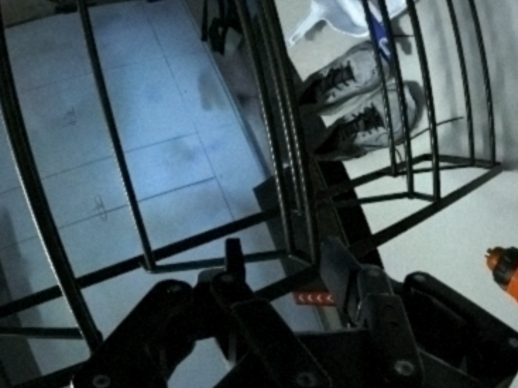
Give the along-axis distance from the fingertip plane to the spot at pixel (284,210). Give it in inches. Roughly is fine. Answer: 6in.
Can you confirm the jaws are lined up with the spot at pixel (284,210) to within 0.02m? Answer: No.
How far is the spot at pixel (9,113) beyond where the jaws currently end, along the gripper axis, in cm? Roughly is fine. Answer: 3cm.
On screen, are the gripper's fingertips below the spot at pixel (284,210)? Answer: Yes.
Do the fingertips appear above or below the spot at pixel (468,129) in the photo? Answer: Below.
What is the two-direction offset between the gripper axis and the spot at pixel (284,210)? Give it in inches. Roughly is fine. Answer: Right by 1in, then down by 1in.
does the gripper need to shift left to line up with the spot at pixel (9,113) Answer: Yes.
